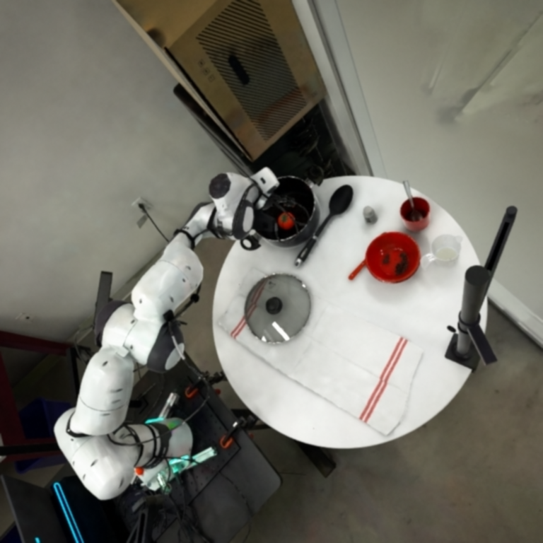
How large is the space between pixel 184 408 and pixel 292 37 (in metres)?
1.18

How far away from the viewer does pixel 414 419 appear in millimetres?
1144

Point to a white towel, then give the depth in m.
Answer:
(331, 351), 1.293 m

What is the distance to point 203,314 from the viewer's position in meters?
2.40

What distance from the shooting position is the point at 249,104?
3.986ft

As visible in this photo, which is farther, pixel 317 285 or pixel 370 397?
pixel 317 285

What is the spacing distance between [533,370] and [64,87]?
220.4cm

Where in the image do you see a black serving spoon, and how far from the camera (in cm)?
(341, 205), 143.8 cm

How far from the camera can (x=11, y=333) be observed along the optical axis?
229.6cm

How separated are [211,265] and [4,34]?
1448mm

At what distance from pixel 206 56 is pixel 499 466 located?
1803 millimetres

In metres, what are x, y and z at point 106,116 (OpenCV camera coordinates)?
(-0.719, -0.676, 1.777)

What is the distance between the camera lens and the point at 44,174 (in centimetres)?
180.7

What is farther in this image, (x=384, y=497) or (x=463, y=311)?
(x=384, y=497)

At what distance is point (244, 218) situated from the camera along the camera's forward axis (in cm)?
109.4

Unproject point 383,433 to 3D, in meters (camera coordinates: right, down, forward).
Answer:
(0.317, 0.459, 1.156)

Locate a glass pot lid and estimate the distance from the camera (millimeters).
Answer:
(268,305), 1362 millimeters

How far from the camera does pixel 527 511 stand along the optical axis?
1551 millimetres

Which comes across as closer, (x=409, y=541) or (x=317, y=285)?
(x=317, y=285)

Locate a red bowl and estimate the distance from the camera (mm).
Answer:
(378,270), 1286 mm

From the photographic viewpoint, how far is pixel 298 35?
44.88 inches
